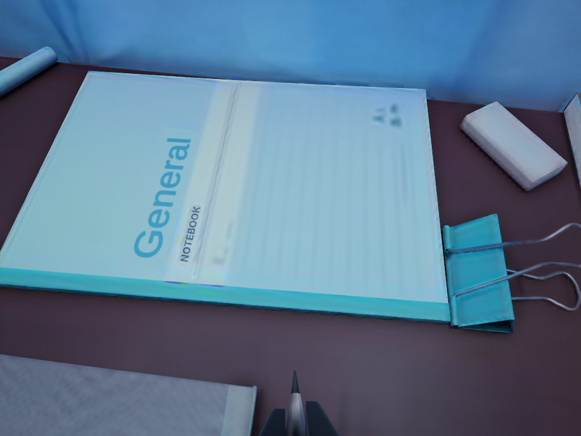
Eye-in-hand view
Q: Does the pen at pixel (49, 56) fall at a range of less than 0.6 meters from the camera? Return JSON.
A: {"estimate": true}
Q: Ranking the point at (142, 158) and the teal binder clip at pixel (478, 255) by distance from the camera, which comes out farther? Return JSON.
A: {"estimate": "point at (142, 158)"}
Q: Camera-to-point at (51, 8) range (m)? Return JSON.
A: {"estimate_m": 0.257}
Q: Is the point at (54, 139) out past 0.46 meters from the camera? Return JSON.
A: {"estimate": false}
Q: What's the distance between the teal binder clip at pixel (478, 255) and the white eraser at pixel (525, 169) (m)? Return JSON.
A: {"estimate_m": 0.061}
